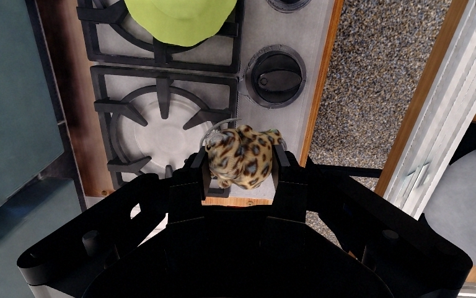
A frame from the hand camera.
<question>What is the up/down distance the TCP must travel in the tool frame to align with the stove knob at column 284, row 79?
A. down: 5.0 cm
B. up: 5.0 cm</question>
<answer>B</answer>
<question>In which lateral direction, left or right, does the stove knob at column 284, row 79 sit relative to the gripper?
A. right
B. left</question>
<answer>A</answer>
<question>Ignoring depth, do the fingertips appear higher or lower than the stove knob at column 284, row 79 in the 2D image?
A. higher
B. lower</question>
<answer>B</answer>
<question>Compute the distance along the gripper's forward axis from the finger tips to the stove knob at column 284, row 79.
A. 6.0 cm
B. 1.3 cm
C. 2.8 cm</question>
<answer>A</answer>
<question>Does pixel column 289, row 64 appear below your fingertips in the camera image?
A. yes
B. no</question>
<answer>B</answer>
